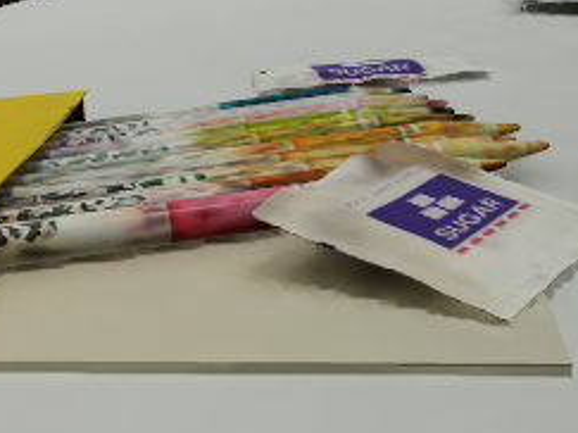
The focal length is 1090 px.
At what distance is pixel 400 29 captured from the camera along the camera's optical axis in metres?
0.389

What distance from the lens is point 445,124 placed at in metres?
0.229

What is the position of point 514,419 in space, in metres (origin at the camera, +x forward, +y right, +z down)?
(0.133, 0.025, 0.023)

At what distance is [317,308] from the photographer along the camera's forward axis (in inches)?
6.31

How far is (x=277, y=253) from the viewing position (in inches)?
7.15

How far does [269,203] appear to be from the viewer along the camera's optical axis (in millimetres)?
173

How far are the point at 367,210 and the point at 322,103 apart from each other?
8.5 cm

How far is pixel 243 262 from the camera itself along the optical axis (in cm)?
17.8

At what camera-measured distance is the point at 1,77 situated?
351mm

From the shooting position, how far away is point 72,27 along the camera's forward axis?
17.65 inches

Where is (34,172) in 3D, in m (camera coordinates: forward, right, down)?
(0.212, -0.051, -0.009)

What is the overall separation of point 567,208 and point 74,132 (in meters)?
0.105
